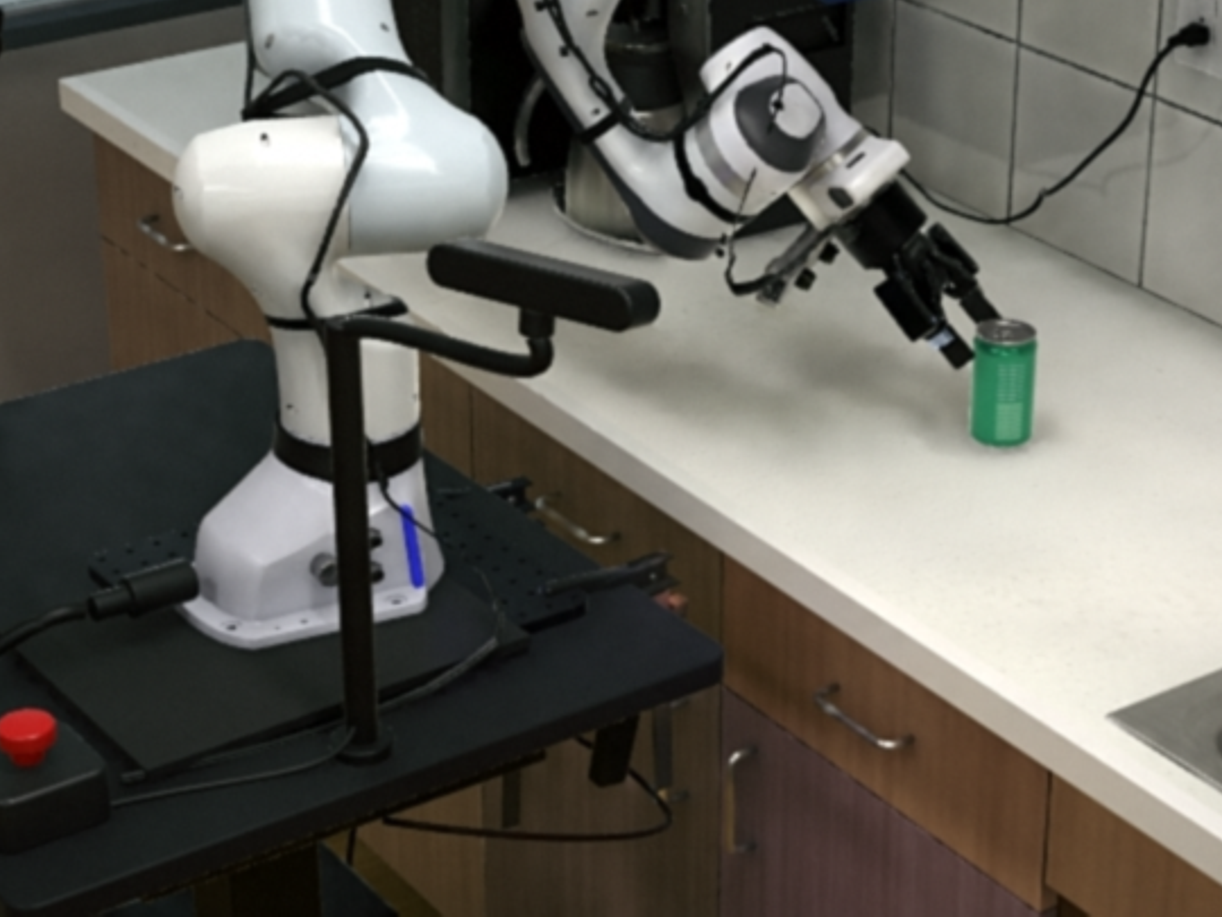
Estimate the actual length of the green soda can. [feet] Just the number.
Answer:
0.4
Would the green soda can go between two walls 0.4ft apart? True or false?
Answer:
true
